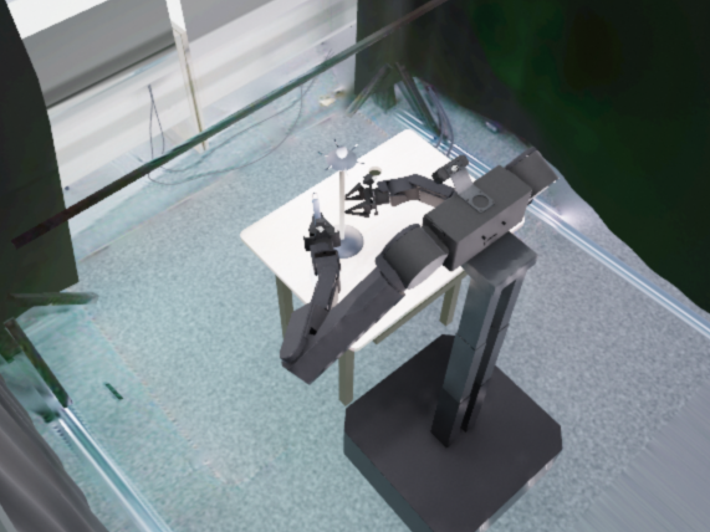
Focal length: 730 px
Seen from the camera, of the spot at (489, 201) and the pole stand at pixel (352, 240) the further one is the pole stand at pixel (352, 240).
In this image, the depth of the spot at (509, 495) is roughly 2.44 m.
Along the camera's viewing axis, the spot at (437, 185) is 2.26 m out.
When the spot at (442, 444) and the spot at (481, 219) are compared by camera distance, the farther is the spot at (442, 444).
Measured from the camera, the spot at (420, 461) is 2.51 m away.
